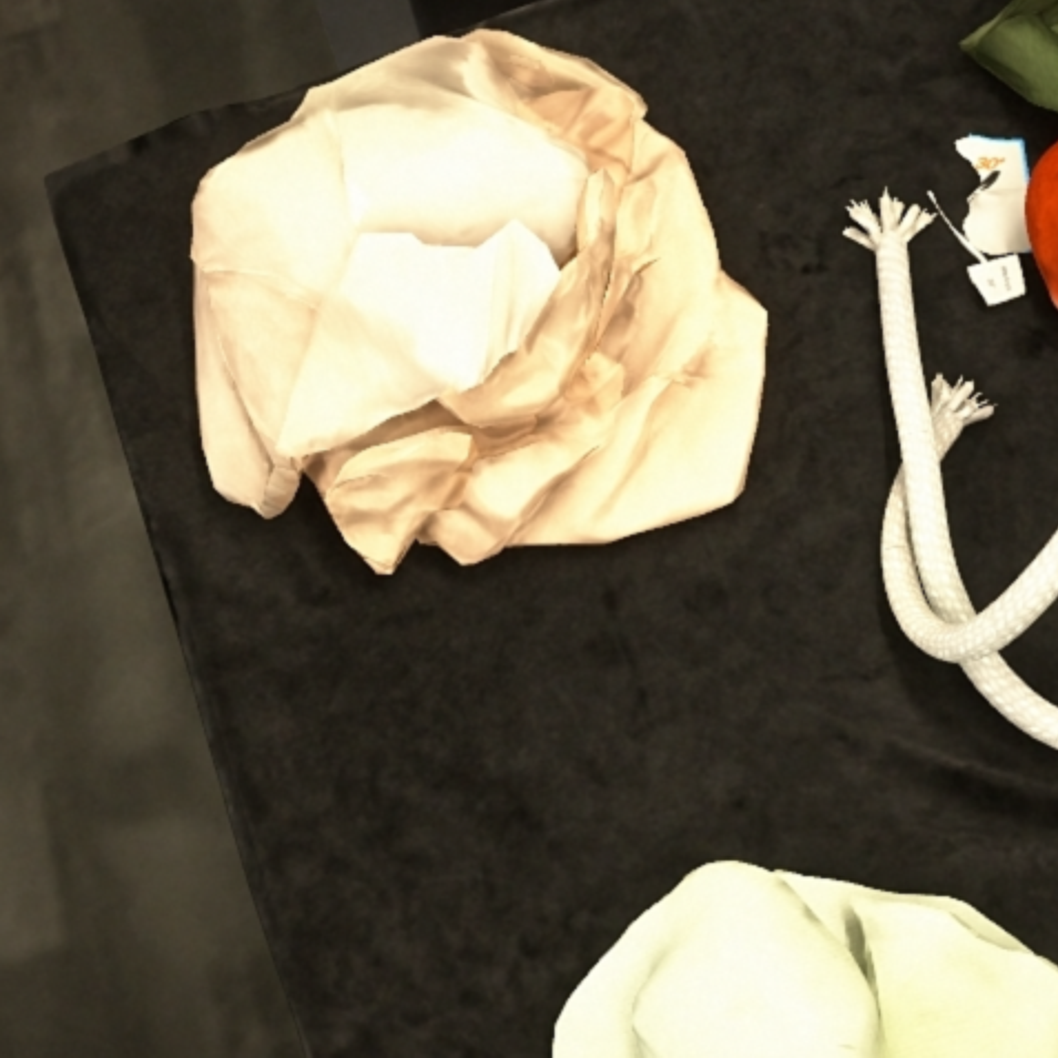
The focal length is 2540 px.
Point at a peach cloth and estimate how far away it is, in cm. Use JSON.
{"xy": [371, 271], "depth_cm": 86.7}
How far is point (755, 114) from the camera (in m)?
0.983
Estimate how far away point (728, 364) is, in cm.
93.6
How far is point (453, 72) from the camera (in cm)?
92.3
